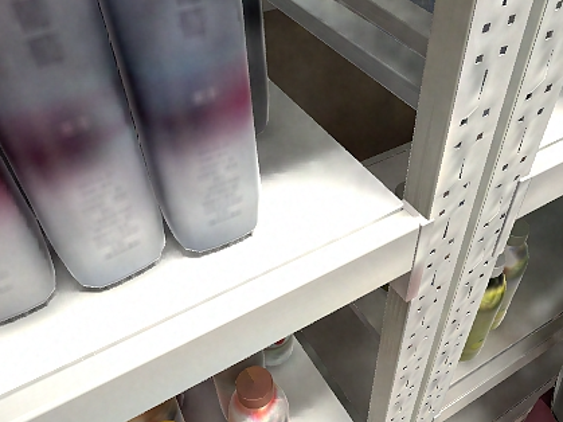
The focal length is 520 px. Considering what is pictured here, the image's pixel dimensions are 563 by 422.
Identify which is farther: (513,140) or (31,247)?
(513,140)

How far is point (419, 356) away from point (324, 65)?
0.57 m

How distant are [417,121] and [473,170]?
0.190 feet

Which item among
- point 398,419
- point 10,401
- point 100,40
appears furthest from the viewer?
point 398,419

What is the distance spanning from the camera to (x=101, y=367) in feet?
0.97

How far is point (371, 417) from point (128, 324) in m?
0.42

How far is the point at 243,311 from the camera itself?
12.52 inches

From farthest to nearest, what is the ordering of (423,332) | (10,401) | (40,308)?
1. (423,332)
2. (40,308)
3. (10,401)

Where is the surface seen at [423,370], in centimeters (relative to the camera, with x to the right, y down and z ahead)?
(15.5, 17.3, 55.6)

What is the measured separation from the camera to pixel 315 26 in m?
0.42

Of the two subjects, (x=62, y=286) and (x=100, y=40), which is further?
(x=62, y=286)

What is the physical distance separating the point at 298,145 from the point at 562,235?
68.9 cm

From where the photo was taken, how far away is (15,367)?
0.30m

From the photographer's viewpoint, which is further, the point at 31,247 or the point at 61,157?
the point at 31,247

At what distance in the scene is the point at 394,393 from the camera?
55.0 centimetres

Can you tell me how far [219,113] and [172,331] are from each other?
12.9cm

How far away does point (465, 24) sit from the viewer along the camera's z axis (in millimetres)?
266

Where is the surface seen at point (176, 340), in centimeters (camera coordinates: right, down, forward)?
(-6.0, 7.4, 30.5)

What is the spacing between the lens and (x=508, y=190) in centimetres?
39.6

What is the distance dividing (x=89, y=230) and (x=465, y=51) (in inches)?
8.89

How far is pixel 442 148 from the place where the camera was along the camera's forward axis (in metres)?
0.32

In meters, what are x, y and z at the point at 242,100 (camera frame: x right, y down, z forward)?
(-0.021, -0.060, 0.285)

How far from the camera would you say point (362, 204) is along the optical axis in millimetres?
377
